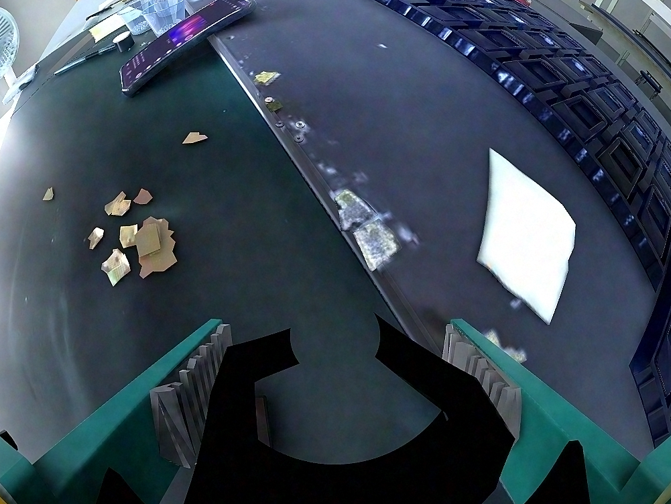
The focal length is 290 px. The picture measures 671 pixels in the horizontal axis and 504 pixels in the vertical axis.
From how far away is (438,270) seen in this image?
0.14m

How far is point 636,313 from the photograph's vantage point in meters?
0.14

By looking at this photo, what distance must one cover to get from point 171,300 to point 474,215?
0.19 m

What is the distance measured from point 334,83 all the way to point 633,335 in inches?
11.70

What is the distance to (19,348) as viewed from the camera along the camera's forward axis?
0.420 ft

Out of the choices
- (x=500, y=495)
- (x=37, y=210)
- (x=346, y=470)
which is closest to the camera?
(x=346, y=470)

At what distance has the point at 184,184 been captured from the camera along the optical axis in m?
0.19

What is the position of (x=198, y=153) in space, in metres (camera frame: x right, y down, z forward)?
(-0.104, -0.075, 0.197)

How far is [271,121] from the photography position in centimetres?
19.2

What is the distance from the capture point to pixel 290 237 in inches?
6.86

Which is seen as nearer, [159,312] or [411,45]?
[159,312]

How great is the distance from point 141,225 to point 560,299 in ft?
0.91

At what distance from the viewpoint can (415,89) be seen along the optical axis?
19.7cm

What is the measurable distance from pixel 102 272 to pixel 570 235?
321mm

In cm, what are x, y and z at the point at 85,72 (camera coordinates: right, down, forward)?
(-36.9, -26.5, 26.0)

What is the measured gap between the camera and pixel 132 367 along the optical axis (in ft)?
0.45

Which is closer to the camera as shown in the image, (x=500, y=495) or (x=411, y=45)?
(x=500, y=495)
